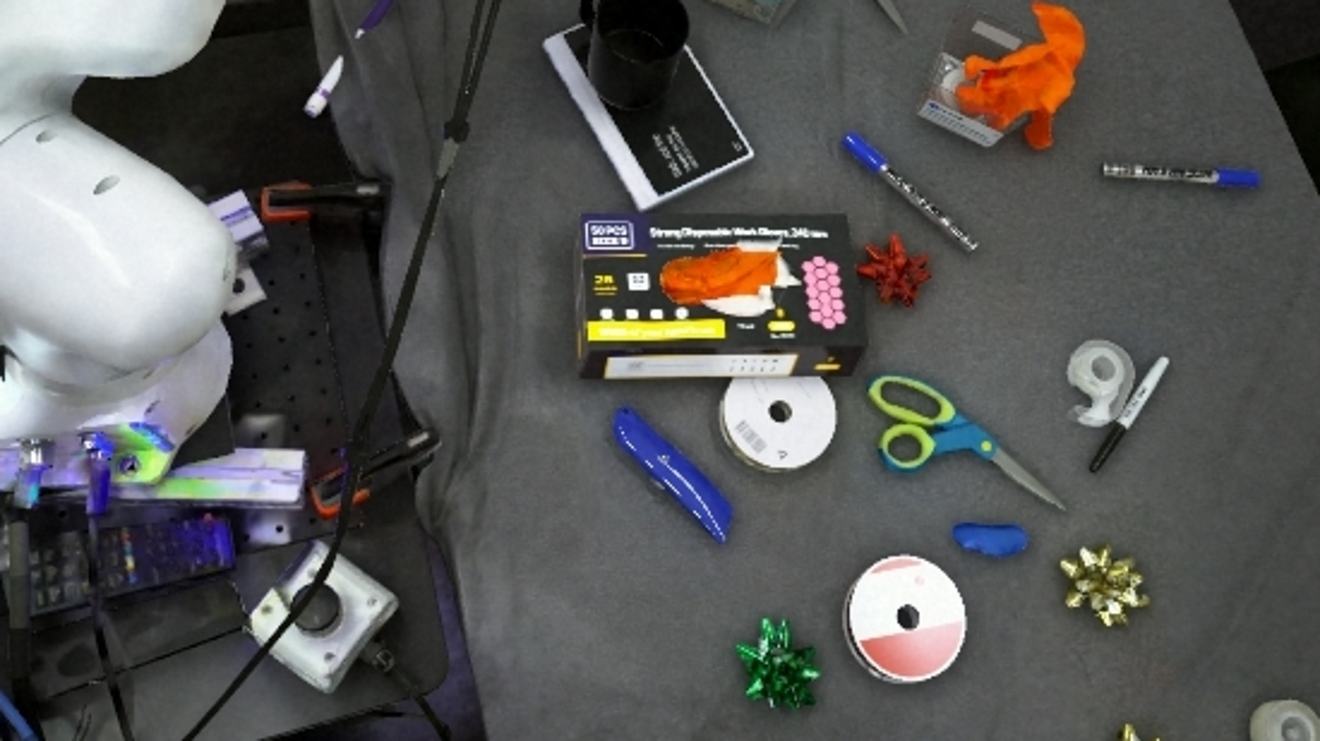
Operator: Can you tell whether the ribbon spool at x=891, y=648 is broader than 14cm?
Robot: No
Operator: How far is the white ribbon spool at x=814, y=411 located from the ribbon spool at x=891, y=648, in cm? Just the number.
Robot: 20.4
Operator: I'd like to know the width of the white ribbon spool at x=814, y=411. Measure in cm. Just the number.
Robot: 10.1
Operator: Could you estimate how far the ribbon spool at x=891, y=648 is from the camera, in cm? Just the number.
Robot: 111.6
